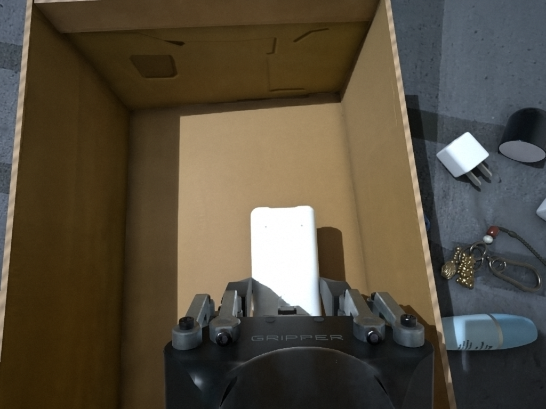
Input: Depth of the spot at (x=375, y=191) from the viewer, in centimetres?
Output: Roughly 23.9 cm.
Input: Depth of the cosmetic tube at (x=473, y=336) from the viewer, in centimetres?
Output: Roughly 24.9 cm.
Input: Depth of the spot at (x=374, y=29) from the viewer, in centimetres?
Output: Roughly 22.2 cm.
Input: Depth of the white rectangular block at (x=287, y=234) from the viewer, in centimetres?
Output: Roughly 22.4 cm.
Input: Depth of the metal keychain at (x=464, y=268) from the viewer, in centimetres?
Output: Roughly 27.6 cm.
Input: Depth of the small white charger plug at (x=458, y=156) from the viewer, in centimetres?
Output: Roughly 27.9 cm.
